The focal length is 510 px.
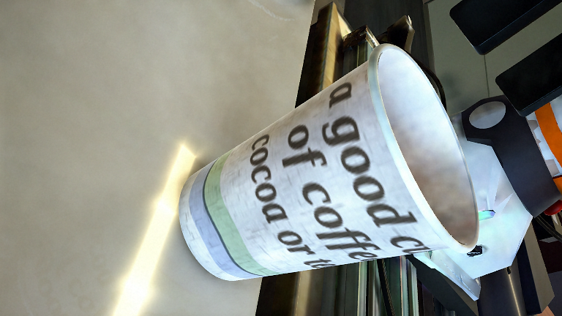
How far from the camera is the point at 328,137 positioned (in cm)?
18.5

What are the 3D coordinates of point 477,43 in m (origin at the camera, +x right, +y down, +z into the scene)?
(0.068, -0.039, 0.177)

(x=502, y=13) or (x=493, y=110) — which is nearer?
(x=502, y=13)

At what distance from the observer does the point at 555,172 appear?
45.8 centimetres

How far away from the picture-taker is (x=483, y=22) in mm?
178

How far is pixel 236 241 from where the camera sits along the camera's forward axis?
0.721ft

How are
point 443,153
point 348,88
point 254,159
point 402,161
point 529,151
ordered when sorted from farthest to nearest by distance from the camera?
point 529,151 > point 443,153 > point 254,159 > point 348,88 > point 402,161

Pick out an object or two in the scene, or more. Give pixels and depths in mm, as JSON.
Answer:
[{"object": "paper cup", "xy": [390, 170], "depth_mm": 172}]

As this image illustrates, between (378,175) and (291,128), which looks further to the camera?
(291,128)

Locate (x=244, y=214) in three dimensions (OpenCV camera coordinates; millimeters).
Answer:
(-15, 23, 212)

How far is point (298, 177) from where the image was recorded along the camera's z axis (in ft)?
0.636

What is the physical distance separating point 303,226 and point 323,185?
0.070 ft

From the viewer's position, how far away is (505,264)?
56.4 cm

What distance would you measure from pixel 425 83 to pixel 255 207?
0.319ft

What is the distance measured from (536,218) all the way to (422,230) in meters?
1.001

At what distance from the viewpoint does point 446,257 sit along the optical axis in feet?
1.801

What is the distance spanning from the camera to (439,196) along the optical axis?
0.235 m

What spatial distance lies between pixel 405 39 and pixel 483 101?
25.6 centimetres
